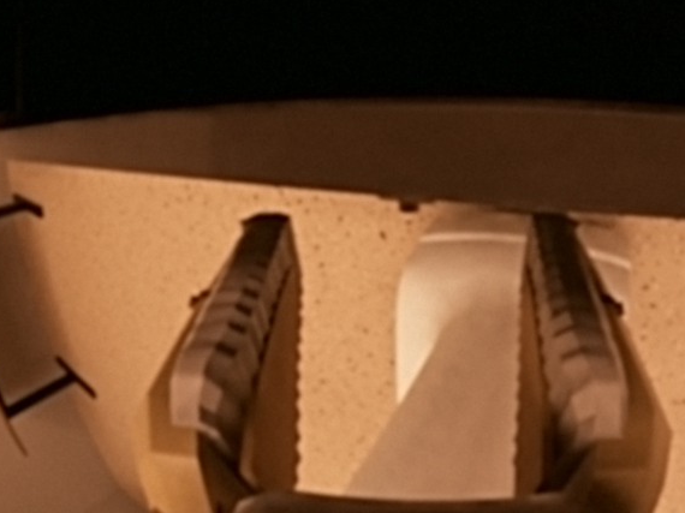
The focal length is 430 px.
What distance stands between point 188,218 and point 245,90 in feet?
3.919

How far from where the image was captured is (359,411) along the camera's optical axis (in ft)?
4.052

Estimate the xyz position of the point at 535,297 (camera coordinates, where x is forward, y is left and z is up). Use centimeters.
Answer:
(9.2, -4.4, -1.1)

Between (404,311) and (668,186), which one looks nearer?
(668,186)

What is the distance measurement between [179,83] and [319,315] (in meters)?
0.949

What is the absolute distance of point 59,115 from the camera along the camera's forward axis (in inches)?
9.06

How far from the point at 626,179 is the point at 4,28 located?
1.105 feet

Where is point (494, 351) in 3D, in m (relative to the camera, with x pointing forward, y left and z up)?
(0.451, -0.165, -0.110)

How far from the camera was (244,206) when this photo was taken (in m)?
1.182

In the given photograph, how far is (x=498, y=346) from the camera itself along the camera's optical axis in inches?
18.04

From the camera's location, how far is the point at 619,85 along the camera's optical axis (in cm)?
13.6

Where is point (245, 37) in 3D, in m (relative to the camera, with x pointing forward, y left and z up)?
(0.224, 0.061, 0.124)

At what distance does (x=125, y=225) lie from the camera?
62.83 inches

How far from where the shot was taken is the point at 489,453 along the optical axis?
333 millimetres

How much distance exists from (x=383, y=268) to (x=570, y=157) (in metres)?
0.952

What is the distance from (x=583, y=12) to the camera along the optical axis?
133 millimetres

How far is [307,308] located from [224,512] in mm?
1130

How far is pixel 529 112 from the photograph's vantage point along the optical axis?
61mm

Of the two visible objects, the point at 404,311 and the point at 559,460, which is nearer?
the point at 559,460

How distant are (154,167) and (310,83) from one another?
4.77 inches
